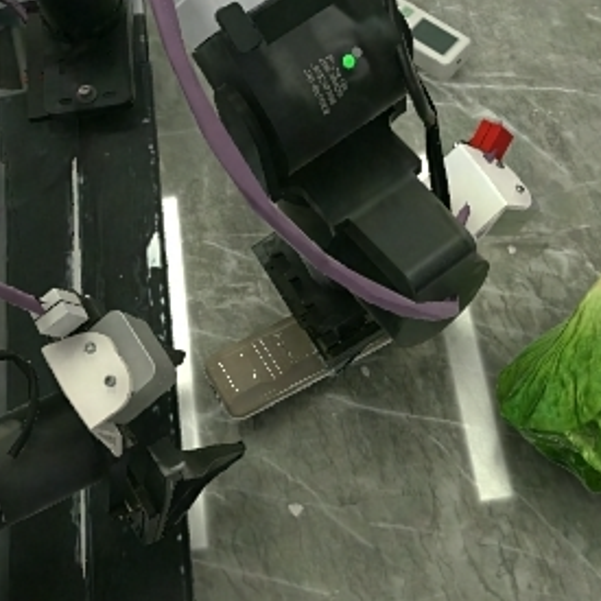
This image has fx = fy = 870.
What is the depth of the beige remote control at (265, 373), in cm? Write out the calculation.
Physical span ≈ 5.2 cm
Opposite edges: (247, 336), (279, 400)
Apparent span = sqrt((279 - 247)^2 + (400 - 336)^2) = 72 px
Distance = focal length * physical span / apparent span = 870 * 5.2 / 72 = 62.8 cm
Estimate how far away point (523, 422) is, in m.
0.534
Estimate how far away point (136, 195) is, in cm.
67.7
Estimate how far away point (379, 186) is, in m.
0.388
